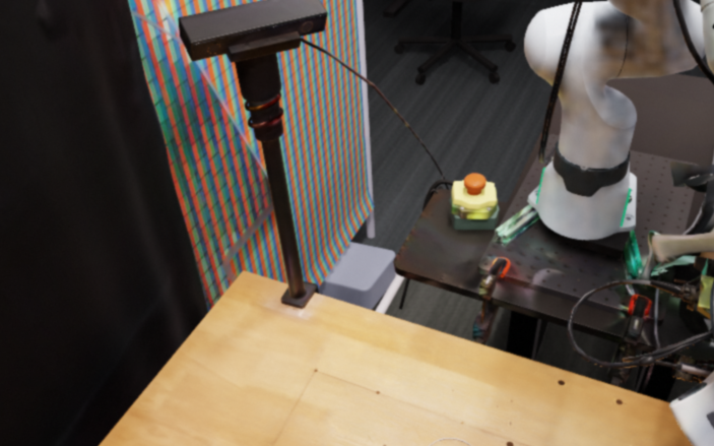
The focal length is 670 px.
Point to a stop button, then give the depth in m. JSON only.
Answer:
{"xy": [479, 213], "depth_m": 1.230}

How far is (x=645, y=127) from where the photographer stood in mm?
1491

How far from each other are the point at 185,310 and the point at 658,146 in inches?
41.13

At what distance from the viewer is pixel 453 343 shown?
1.040 meters

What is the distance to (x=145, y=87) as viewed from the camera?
111.6 centimetres

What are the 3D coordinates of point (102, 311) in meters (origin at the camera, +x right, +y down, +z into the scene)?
(-0.394, 0.136, 1.040)

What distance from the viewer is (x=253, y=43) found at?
0.813 m

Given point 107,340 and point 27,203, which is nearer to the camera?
point 27,203

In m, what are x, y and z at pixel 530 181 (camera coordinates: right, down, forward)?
(0.346, -0.083, 1.346)

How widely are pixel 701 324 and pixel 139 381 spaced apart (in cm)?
93.4

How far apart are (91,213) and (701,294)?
81.3 centimetres

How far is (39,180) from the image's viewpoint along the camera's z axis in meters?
0.865

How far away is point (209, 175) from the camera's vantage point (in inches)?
57.91

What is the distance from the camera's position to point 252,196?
1658 millimetres

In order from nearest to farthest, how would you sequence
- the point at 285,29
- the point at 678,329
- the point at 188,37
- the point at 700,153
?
1. the point at 188,37
2. the point at 285,29
3. the point at 678,329
4. the point at 700,153

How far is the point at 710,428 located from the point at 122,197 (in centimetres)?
86.5

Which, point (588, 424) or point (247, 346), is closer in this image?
point (588, 424)

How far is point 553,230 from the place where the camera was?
3.852 ft
